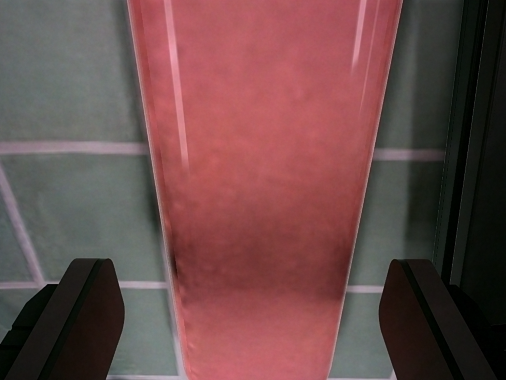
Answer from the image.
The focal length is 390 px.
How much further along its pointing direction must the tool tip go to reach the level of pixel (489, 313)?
0.005 m
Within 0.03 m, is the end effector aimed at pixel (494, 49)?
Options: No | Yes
No
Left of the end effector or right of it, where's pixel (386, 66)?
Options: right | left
right
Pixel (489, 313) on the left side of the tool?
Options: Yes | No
No
